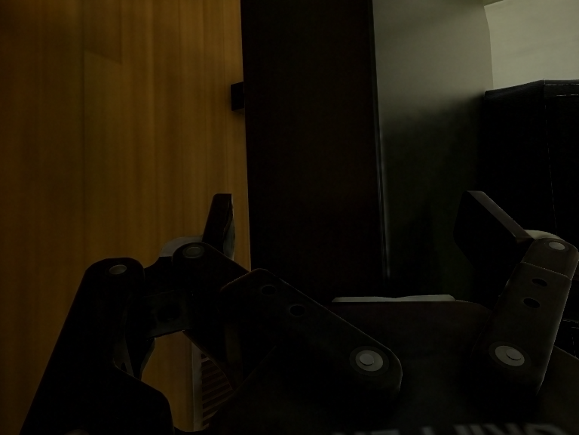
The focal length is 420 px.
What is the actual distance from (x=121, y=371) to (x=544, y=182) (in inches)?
14.00

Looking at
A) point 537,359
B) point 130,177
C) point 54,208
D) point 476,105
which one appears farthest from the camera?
point 130,177

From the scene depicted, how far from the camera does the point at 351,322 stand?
3.62 inches

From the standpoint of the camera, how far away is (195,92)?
71.0cm

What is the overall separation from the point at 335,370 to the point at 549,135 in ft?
1.238

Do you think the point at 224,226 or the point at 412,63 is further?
the point at 412,63

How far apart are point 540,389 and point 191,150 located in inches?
26.22

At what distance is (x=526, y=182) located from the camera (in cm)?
34.2

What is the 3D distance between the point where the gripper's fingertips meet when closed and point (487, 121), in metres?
0.301

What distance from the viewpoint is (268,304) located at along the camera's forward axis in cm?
8.6

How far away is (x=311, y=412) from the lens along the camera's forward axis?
0.072m

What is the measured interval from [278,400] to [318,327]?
0.049 ft

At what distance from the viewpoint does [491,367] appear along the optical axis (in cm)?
7.3

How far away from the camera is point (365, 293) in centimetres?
12.7

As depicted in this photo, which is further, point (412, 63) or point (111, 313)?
point (412, 63)

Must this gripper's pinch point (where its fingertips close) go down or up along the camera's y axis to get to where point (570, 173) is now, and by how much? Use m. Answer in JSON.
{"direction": "up", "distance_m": 0.028}

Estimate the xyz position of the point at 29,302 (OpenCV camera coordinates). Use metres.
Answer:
(-0.285, 0.093, 0.458)

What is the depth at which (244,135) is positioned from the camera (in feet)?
2.706

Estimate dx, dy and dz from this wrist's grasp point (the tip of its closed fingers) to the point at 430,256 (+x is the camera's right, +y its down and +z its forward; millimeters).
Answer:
(39, 24, 7)

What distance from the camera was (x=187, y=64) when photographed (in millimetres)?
696

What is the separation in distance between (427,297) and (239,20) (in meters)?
0.850

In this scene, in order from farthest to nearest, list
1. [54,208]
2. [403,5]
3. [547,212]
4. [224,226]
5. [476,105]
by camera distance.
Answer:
[54,208] → [476,105] → [547,212] → [403,5] → [224,226]

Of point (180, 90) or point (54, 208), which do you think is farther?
point (180, 90)

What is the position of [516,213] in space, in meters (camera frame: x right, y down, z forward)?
(0.177, -0.003, 0.327)

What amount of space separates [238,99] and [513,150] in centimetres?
53.3

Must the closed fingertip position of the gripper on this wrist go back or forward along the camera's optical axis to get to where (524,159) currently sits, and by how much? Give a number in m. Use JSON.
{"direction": "forward", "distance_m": 0.187}

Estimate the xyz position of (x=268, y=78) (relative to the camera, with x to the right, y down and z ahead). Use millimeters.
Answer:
(-7, -48, 146)
